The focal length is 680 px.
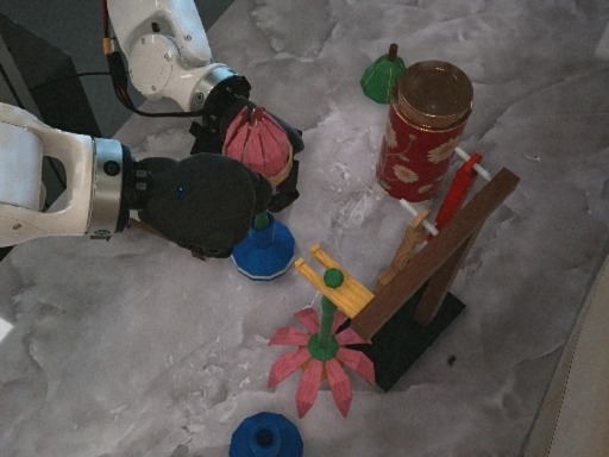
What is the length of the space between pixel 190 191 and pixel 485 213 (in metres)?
0.273

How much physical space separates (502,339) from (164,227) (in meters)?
0.507

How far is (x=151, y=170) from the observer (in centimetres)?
58.0

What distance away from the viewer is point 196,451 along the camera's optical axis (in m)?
0.806

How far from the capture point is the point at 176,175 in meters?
0.587

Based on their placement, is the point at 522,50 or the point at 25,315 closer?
the point at 25,315

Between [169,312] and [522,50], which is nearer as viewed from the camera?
[169,312]

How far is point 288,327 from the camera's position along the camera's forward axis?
0.783 m

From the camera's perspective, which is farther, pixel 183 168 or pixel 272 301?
pixel 272 301

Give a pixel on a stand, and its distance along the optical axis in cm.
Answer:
(413, 325), 88.0 cm

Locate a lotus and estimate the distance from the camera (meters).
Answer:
[315, 360], 0.755 meters

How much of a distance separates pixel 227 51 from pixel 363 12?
24.4 centimetres

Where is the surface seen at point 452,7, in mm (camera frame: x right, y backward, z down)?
(255, -1169, -379)

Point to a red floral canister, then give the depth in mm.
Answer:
[401,170], 918 mm

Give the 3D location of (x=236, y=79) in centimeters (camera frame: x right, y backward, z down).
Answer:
(-8.5, -84.1, -18.4)

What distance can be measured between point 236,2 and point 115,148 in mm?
698

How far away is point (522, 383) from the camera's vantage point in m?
0.855

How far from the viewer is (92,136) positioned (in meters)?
1.396

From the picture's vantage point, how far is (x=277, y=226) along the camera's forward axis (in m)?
0.908

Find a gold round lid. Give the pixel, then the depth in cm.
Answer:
(420, 82), 83.6 cm

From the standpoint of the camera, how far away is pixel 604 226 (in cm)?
96.8
